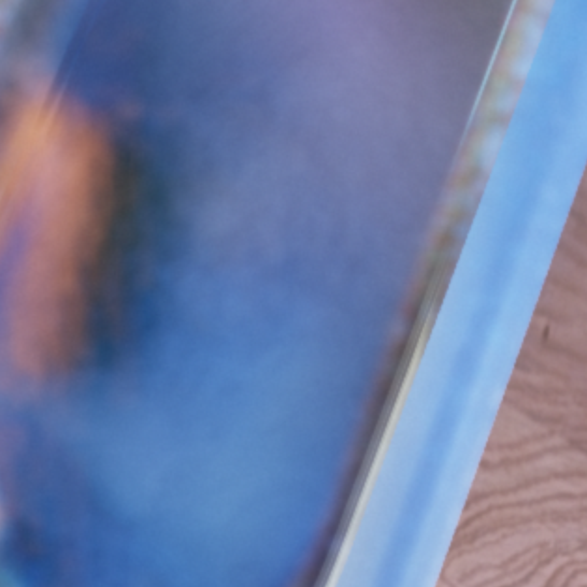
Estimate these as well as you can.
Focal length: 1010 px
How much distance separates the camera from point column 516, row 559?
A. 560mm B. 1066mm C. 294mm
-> C. 294mm
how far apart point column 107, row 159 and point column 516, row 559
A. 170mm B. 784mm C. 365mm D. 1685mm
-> A. 170mm
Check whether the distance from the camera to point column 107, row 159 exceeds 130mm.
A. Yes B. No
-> A. Yes
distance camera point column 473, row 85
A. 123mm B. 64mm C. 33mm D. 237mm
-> D. 237mm
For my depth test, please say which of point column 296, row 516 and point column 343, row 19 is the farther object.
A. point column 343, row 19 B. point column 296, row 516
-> A. point column 343, row 19
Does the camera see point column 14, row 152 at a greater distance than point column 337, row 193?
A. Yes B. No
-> A. Yes
